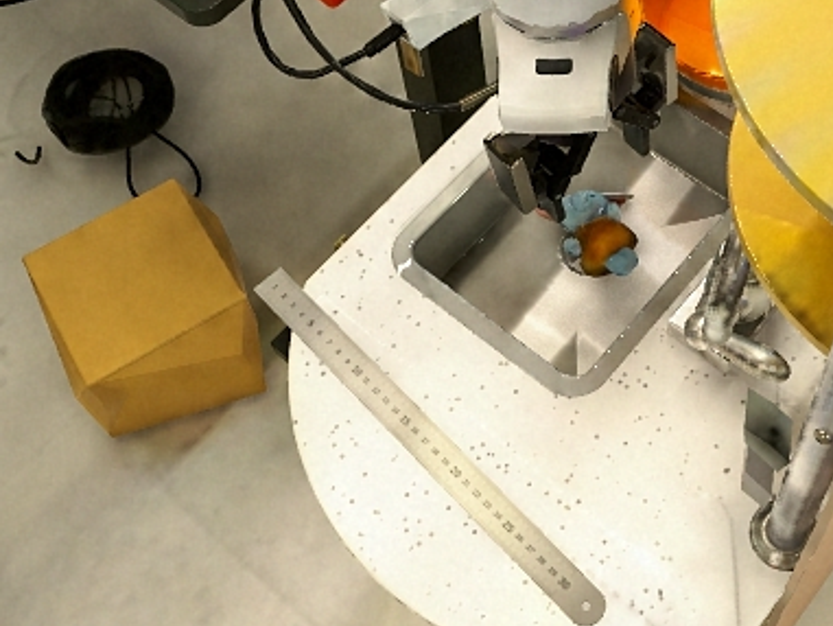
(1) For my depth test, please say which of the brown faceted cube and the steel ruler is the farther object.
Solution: the brown faceted cube
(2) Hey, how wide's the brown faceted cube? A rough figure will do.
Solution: 0.20m
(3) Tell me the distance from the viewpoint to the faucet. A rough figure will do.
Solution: 0.72m
